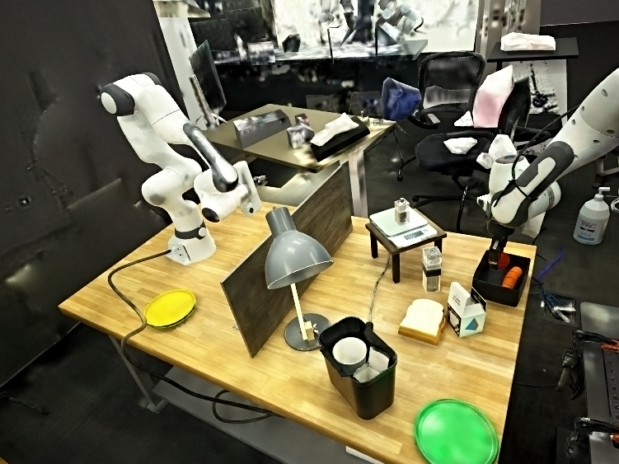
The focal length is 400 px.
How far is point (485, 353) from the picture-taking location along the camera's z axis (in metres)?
1.090

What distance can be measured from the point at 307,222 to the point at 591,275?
6.025 ft

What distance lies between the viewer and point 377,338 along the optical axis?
977 mm

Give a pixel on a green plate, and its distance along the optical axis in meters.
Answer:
(459, 424), 0.928 meters

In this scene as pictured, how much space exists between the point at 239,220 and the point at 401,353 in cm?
103.5

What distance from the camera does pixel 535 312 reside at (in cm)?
209.0

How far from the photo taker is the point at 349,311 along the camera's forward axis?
4.239 ft

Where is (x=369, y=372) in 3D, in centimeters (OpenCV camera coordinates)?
(15.3, 35.6, 102.4)

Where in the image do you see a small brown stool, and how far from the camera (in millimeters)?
[440,236], 1318 millimeters

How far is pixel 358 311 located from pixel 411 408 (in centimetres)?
36.2

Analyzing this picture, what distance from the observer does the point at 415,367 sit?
3.562ft

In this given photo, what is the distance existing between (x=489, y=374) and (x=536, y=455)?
0.793m

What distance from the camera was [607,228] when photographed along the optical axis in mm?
2565

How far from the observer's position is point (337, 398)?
41.03 inches

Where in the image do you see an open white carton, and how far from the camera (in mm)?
(462, 313), 1098 mm

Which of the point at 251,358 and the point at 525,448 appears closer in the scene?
the point at 251,358

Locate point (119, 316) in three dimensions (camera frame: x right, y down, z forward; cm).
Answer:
(-68.0, 30.0, 144.0)

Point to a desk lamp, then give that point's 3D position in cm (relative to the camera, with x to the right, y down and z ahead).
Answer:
(297, 248), at (-2.4, 3.4, 82.3)

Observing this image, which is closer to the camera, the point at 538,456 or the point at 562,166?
the point at 562,166

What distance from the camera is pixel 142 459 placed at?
1739 millimetres

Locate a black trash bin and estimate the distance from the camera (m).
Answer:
(377, 392), 0.924 m
